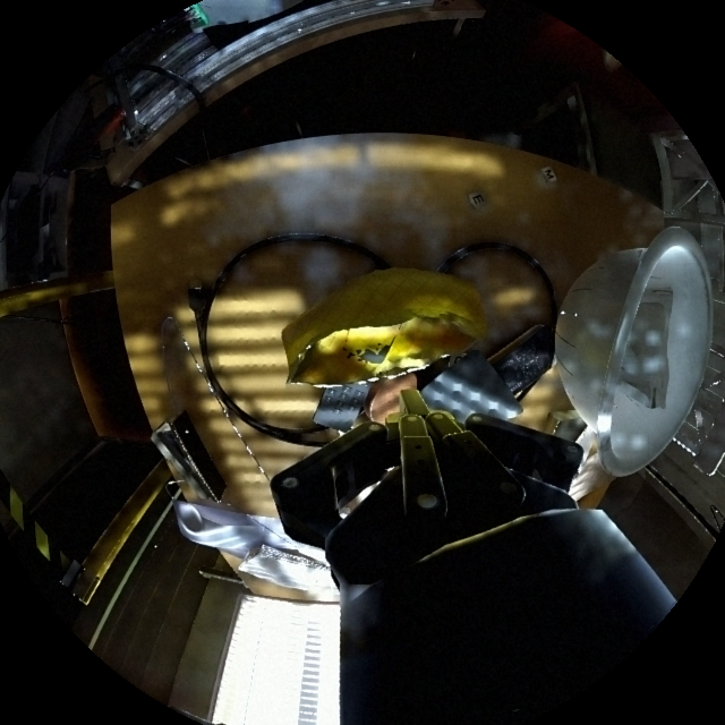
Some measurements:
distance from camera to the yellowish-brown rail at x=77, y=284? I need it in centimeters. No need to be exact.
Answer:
Roughly 47 cm.
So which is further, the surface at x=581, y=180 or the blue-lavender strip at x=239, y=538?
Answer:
The blue-lavender strip at x=239, y=538.
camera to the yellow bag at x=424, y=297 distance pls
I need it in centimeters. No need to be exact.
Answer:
Roughly 24 cm.
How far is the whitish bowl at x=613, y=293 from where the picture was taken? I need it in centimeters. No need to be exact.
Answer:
Roughly 15 cm.
